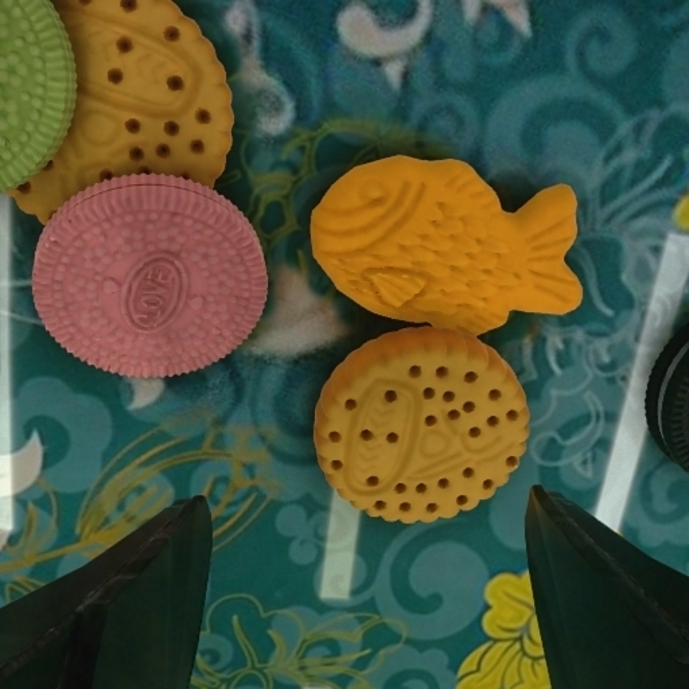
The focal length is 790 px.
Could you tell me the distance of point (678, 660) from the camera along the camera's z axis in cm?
7.6

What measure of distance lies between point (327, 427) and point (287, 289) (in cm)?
3.1

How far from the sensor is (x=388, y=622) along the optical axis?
0.206 metres

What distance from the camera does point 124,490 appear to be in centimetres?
18.2

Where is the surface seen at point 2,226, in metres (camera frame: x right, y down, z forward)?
(-0.069, -0.024, 0.160)

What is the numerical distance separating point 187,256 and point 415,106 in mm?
58

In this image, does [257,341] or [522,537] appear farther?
[522,537]

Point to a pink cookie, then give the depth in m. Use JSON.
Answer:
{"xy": [193, 250], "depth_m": 0.150}

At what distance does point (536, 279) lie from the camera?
0.171 metres

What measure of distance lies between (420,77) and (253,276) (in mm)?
55

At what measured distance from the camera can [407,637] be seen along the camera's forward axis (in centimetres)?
20.9

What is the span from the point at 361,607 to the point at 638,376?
9.1cm

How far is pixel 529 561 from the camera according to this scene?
0.471 ft

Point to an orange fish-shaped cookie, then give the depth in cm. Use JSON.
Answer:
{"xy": [396, 215], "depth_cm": 15.7}

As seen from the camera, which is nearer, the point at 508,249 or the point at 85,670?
the point at 85,670

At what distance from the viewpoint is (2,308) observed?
16.5 cm

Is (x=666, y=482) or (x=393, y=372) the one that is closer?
(x=393, y=372)

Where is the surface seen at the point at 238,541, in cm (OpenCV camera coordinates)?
(-2.6, 4.8, 19.2)

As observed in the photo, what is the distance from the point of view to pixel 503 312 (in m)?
0.175
